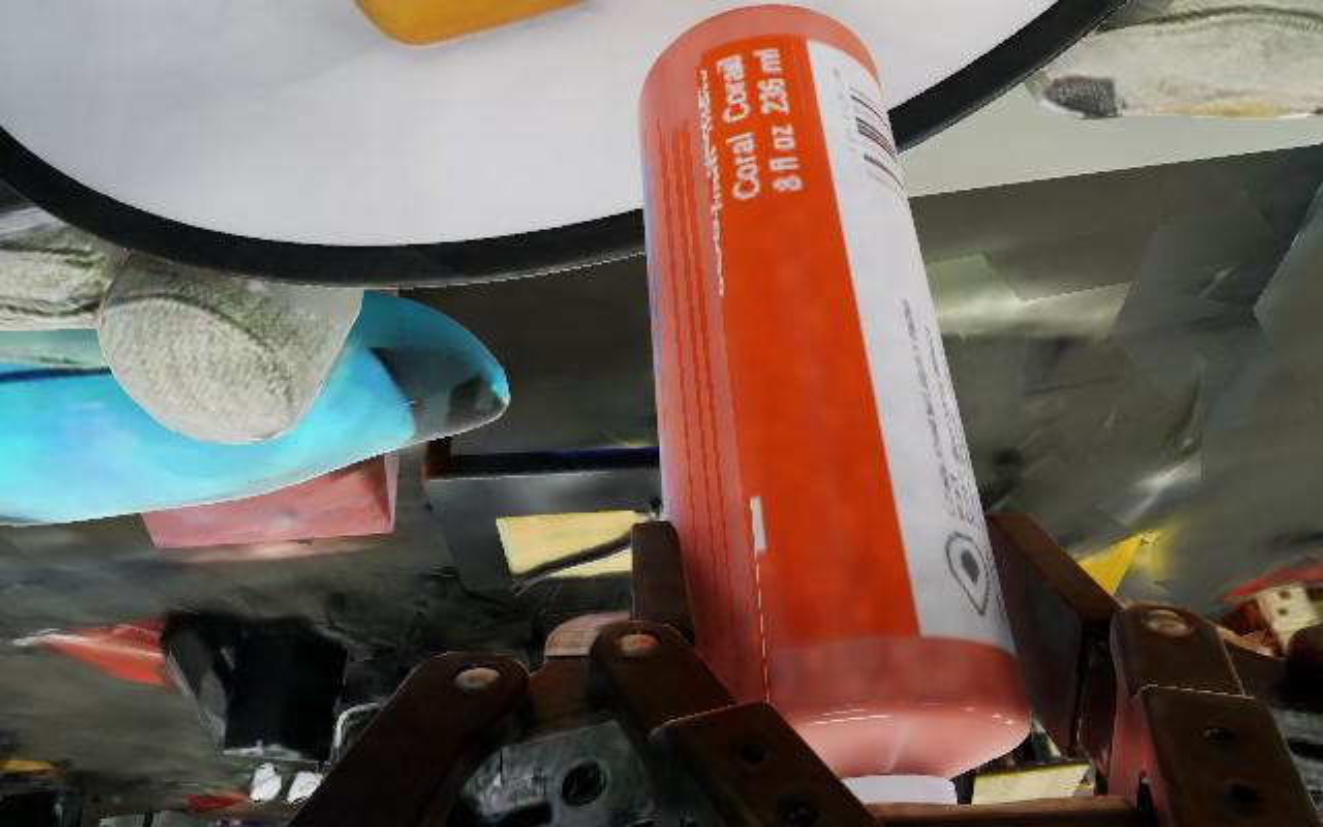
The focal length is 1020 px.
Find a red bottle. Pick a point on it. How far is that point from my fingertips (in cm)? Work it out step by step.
Where the fingertips would meet: at (818, 570), depth: about 16.9 cm
Red bottle: at (749, 209), depth: about 17.0 cm
Forward = object depth - fingertip depth = 17.0 - 16.9 = 0.1 cm
Right of the fingertips: about -1.2 cm
Down from the fingertips: about -6.0 cm
Straight-line distance = sqrt(forward^2 + right^2 + down^2) = sqrt(0.1^2 + (-1.2)^2 + (-6.0)^2) = 6.1 cm
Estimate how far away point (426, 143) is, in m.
0.616
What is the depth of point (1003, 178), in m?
1.118
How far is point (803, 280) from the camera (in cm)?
16.1
